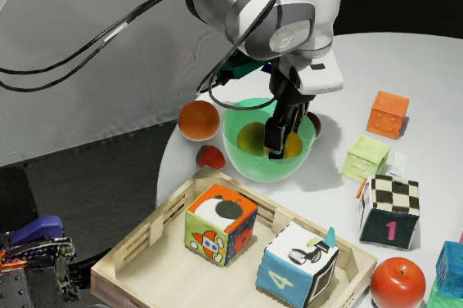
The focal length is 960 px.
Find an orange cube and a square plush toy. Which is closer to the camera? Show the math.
Orange cube: at (383, 113), depth ≈ 163.2 cm
Square plush toy: at (303, 274), depth ≈ 129.7 cm
Depths: 129.7 < 163.2
Closer: square plush toy
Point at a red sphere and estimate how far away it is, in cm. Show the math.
Position in the image: (405, 287)
Edge pixels: (373, 273), (422, 298)
Size in pixels = sqrt((422 - 373)^2 + (298 - 273)^2) = 55 px
Physical size ≈ 7.3 cm
Distance from the camera = focal length * physical size / size in pixels = 960 * 7.3 / 55 = 127.4 cm
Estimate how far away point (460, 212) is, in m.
1.521
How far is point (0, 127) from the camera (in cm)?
251.5
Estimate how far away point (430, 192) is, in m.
1.553
